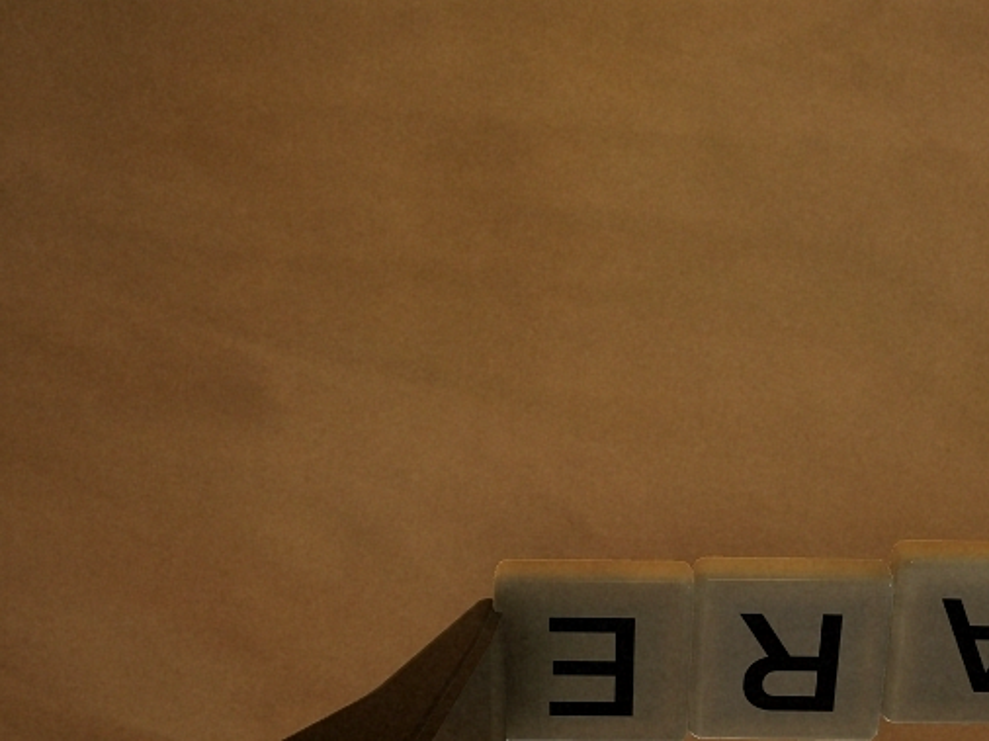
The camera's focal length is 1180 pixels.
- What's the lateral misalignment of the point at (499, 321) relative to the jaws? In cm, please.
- 3.3 cm to the left
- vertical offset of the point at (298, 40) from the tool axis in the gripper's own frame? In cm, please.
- 6.5 cm up
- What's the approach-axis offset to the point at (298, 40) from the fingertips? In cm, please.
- 2.5 cm
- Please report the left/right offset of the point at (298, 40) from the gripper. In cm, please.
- 5.4 cm to the left
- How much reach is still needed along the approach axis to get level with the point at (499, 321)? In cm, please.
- 4.0 cm
